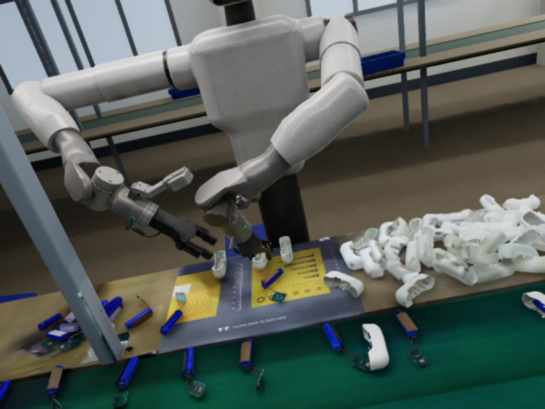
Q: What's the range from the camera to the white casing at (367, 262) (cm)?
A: around 93.9 cm
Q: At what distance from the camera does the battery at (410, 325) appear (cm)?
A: around 76.7 cm
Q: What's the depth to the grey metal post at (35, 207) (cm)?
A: around 69.3 cm
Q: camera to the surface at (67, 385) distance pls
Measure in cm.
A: around 83.9 cm
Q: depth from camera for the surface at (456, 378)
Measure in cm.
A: around 67.3 cm
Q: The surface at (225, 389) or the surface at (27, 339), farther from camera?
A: the surface at (27, 339)
